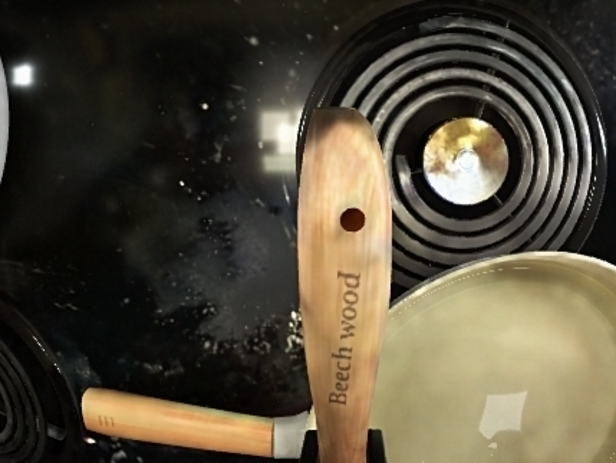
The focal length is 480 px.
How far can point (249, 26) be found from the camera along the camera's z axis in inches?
11.68

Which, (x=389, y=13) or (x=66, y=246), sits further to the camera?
(x=66, y=246)

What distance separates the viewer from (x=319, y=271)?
0.356 ft

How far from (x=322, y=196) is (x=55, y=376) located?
1.158 feet

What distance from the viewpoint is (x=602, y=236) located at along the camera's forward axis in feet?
1.020

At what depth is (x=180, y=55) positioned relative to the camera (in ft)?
0.992

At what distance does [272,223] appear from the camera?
12.66 inches

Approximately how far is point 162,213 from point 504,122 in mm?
255

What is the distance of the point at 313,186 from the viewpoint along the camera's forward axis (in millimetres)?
104

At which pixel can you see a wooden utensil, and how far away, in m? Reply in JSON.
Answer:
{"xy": [339, 325], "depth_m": 0.114}

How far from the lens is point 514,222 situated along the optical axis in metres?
0.303

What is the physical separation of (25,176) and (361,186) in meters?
0.320

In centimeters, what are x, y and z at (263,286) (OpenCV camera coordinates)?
(-3.1, 3.8, 33.1)

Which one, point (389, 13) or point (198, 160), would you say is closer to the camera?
point (389, 13)

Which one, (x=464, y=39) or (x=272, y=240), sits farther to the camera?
(x=272, y=240)

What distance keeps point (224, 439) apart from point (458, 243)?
20.5 centimetres

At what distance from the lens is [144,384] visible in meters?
0.352

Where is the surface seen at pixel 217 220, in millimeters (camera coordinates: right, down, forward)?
(-62, -7, 323)
